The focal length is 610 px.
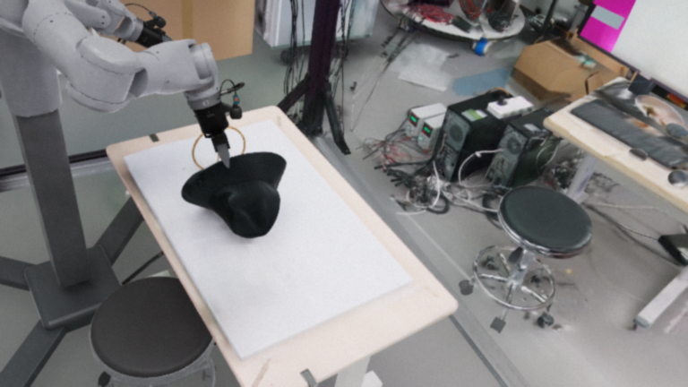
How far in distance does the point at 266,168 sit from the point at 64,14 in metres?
0.610

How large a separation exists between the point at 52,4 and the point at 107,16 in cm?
61.5

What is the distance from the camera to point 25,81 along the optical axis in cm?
143.8

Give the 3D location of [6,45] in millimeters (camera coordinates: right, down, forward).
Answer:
(-746, -328, 1351)

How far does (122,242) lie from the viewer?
7.305 feet

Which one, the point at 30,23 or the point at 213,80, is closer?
the point at 30,23

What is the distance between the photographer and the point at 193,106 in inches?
55.21

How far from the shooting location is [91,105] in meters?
1.076

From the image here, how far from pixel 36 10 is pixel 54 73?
378 millimetres

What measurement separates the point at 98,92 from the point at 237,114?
1.399ft

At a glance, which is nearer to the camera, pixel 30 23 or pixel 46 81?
pixel 30 23

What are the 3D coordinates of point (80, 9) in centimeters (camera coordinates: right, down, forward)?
(-73.8, -51.5, 170.8)

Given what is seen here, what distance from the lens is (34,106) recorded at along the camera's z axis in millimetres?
1494

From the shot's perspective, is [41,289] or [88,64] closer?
[88,64]

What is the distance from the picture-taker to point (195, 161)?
1783mm

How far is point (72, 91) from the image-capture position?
1073 mm

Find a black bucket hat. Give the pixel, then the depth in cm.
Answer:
[230,195], 153.8 cm

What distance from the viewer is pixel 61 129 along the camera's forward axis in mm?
1596
